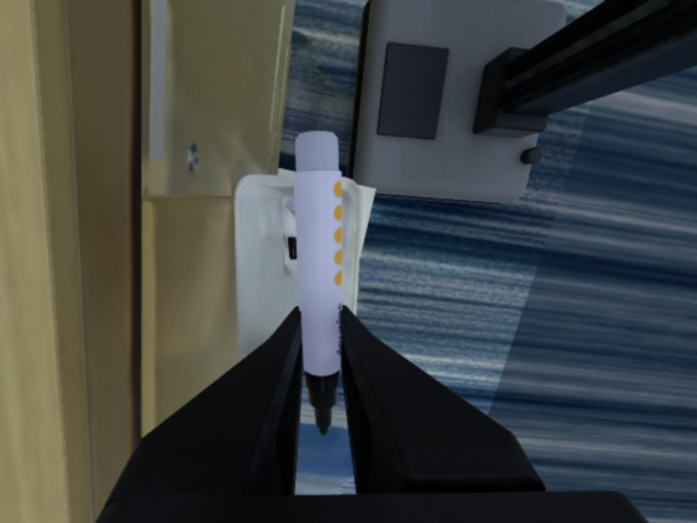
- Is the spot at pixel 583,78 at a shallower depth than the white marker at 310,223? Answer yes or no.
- No
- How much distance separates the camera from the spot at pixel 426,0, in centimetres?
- It's roughly 65.2 cm from the lens.
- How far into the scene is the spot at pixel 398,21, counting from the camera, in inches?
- 25.6 in from the camera.
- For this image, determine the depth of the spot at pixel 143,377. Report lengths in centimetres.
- Its depth is about 14.8 cm.
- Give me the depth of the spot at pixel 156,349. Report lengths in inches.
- The camera is 6.3 in from the spot at pixel 156,349.
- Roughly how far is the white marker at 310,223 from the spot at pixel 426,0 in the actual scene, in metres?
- Just about 0.827 m.
